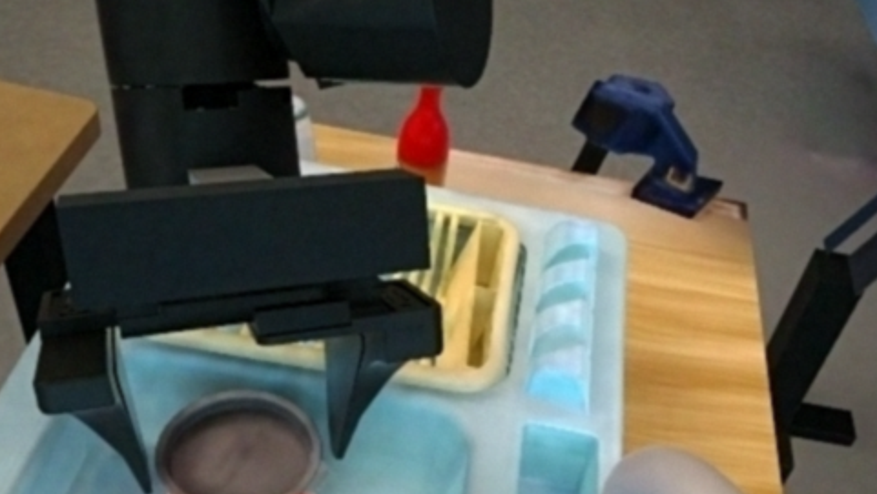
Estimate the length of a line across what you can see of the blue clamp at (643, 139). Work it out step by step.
Real span ≈ 9.4 cm
Edges: (578, 110), (696, 164)
Apparent span = √((696 − 578)² + (164 − 110)²) = 130 px
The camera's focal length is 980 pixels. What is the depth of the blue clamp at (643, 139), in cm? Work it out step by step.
Depth = focal length × real span ÷ apparent span = 980 × 9.4 ÷ 130 = 70.9 cm
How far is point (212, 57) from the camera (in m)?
0.296
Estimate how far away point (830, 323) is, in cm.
138.4
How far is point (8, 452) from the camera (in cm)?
38.9
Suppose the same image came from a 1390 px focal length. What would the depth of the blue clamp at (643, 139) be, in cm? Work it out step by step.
Depth = focal length × real span ÷ apparent span = 1390 × 9.4 ÷ 130 = 100.5 cm
